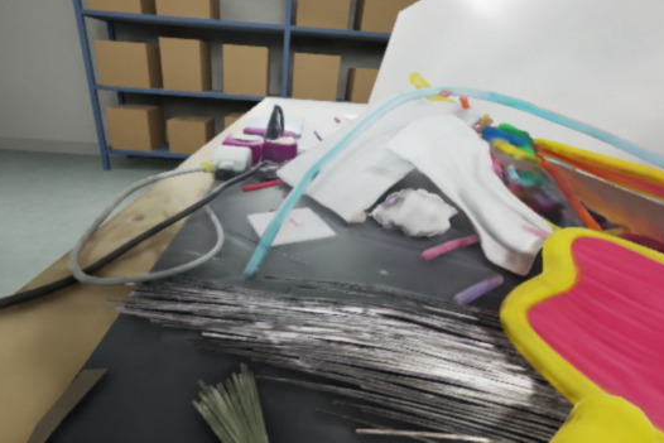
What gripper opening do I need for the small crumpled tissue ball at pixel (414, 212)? 5.9 centimetres
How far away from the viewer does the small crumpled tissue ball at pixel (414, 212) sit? 25.6 centimetres
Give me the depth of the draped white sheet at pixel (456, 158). 27.5 centimetres
